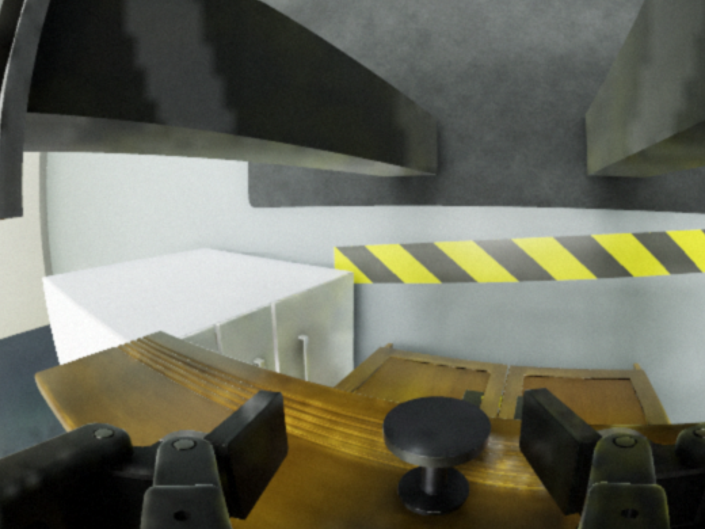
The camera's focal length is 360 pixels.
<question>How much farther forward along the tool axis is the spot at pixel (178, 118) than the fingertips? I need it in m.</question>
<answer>Ignoring sideways offset, the spot at pixel (178, 118) is ahead of the fingertips along the gripper's pointing direction by 0.084 metres.</answer>
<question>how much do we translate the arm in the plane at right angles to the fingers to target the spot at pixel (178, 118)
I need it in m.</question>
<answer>To center the spot at pixel (178, 118) on the tool axis, the gripper moves 0.151 metres left and 0.146 metres up.</answer>
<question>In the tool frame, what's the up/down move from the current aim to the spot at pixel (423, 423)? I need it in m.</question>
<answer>The up/down move of the end effector in its own frame that lines it up with the spot at pixel (423, 423) is 0.014 metres down.</answer>
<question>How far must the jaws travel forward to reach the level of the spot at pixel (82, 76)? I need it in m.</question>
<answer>In the gripper's forward direction, the gap from the tips to the spot at pixel (82, 76) measures 0.012 metres.</answer>
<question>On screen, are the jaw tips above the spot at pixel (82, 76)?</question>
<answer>No.</answer>
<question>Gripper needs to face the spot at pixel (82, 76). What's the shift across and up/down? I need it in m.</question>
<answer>To line the gripper up with the spot at pixel (82, 76), it should move 0.178 metres left and 0.149 metres up.</answer>
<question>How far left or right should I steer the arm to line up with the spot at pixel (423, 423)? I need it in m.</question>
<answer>The left/right displacement of the spot at pixel (423, 423) relative to the tool tip is 0.008 metres right.</answer>
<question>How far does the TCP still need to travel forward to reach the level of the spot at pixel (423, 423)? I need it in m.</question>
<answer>Along where the gripper points, the separation between its tips and the spot at pixel (423, 423) is 0.027 metres.</answer>
